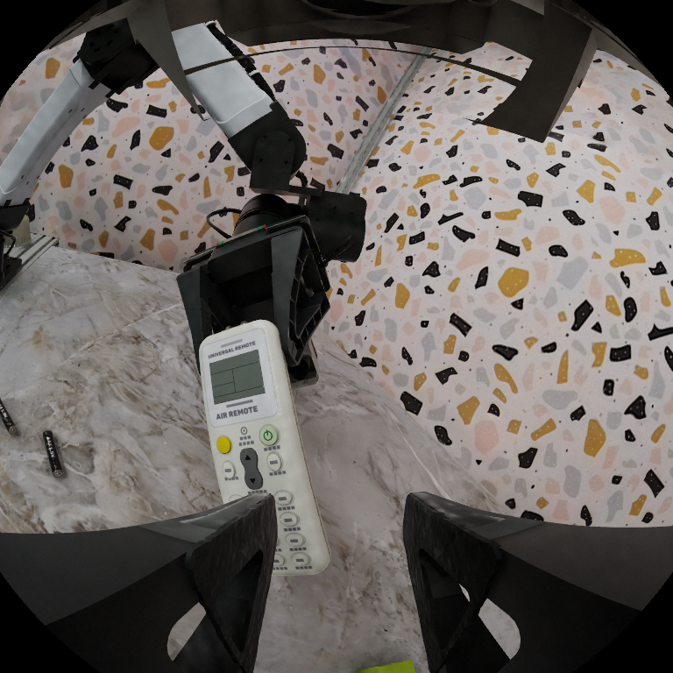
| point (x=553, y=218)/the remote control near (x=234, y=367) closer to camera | The remote control near (x=234, y=367) |
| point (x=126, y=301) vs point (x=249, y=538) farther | Point (x=126, y=301) |
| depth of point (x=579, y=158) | 343mm |
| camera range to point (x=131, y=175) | 471mm |
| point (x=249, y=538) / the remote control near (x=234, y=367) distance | 95mm |
